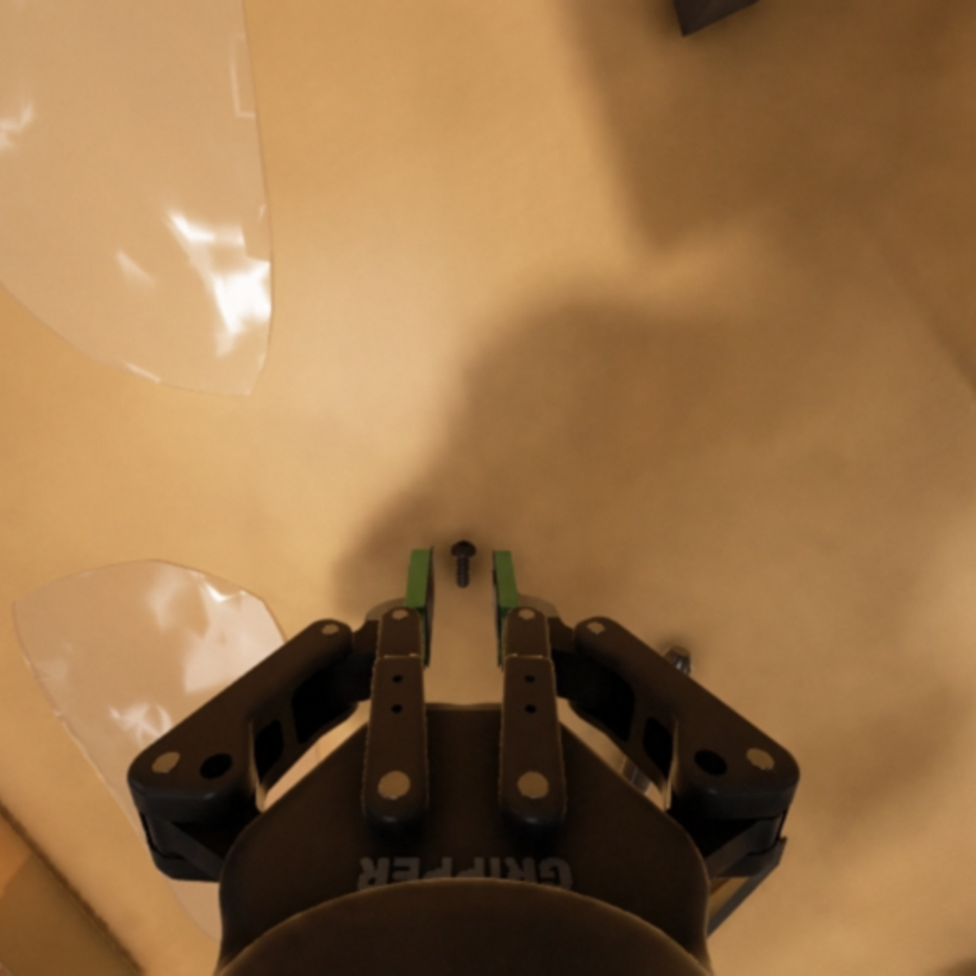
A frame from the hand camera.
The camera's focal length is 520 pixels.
How far apart are the jaw tips and the clear plastic sheet located at <82, 117>?

Around 18.9 centimetres to the clear plastic sheet located at <82, 117>.

How far apart are the jaw tips and the spot at pixel <456, 570>?

Around 1.6 centimetres to the spot at pixel <456, 570>.

